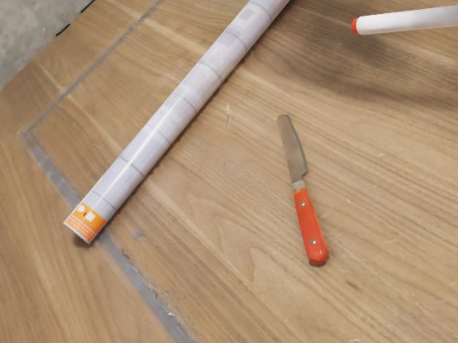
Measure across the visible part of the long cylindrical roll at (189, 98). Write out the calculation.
Real size ≈ 3.8 cm
Opposite edges: (176, 87), (201, 107)
Apparent size = √((201 - 176)² + (107 - 87)²) = 32 px
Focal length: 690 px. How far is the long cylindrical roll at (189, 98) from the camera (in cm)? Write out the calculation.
Depth = focal length · real size / apparent size = 690 · 3.8 / 32 = 81.9 cm
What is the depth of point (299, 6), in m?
0.857
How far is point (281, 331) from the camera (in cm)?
56.5
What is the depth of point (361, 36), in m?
0.747
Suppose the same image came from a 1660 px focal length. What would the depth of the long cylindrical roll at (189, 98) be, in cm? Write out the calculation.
Depth = focal length · real size / apparent size = 1660 · 3.8 / 32 = 197.1 cm
